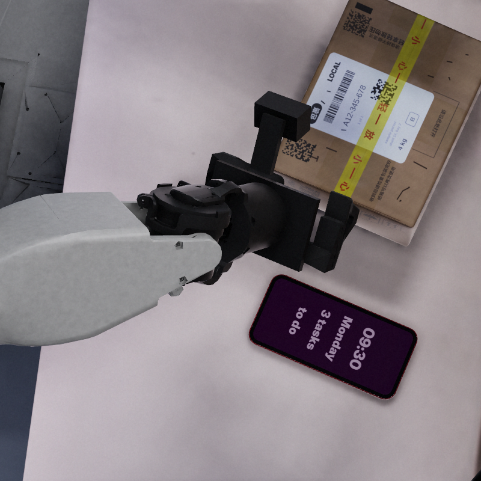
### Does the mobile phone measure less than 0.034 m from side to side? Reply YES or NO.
NO

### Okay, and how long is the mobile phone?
0.16 m

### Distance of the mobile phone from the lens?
1.71 m

